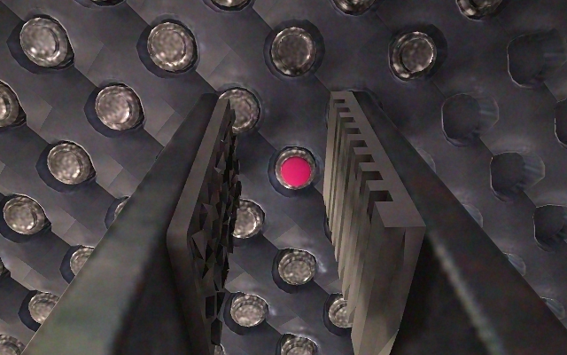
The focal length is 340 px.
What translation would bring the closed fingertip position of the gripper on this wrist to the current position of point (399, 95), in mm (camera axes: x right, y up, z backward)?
(25, 12, -5)

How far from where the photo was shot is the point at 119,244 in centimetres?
3.1

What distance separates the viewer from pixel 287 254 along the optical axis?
0.290 ft

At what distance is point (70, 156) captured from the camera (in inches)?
3.06

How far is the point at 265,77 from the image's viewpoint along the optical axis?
0.07 metres

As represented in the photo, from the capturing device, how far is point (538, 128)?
0.08 m

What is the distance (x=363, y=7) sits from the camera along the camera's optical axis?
0.07 metres

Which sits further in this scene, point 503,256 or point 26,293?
point 26,293

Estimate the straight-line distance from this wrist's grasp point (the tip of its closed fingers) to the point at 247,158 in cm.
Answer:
1.3

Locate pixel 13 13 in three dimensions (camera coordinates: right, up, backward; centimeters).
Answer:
(-5.7, 3.5, -7.3)

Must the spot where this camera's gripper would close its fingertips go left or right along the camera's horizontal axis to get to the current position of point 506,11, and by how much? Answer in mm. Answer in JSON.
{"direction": "right", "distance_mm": 48}

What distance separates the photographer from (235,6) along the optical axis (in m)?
0.07

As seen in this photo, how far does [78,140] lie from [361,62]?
0.07 metres

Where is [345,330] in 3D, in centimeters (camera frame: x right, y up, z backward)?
(1.7, -4.2, -9.5)

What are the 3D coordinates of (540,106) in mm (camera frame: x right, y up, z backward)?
(59, 16, -79)

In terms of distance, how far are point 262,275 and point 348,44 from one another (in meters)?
0.06

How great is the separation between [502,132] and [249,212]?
0.206 ft

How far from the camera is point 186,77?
76mm

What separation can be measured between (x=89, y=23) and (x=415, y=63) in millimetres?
69

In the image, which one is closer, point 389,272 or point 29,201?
point 389,272

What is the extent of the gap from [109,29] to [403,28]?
0.06 m

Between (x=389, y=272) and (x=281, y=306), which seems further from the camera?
(x=281, y=306)

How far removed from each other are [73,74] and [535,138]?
10.6 cm

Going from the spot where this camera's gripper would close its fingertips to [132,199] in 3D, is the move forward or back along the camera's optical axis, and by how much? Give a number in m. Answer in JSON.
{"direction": "back", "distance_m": 0.034}

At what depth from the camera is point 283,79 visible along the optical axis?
0.07m
